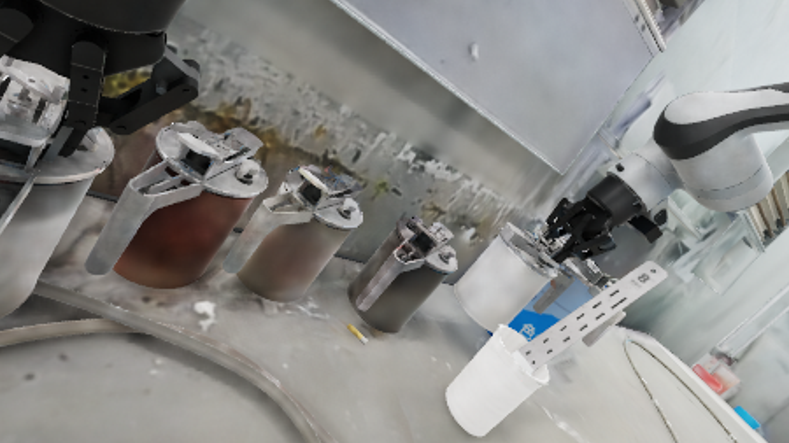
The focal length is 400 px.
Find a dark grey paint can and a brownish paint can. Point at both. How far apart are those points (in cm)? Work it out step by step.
Dark grey paint can: pixel (398, 270), depth ≈ 49.4 cm
Brownish paint can: pixel (300, 207), depth ≈ 46.4 cm
Offset in the image plane ≈ 14.0 cm
Depth offset = 49.4 - 46.4 = 3.0 cm
Total distance = √(offset in the image plane² + depth offset²) = √(14.0² + 3.0²) = 14.3 cm
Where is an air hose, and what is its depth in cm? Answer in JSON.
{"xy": [249, 368], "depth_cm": 37.4}
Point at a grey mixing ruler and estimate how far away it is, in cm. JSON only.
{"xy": [635, 286], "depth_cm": 57.0}
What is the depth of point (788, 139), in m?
1.265
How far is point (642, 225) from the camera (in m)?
0.648
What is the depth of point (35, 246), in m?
0.267
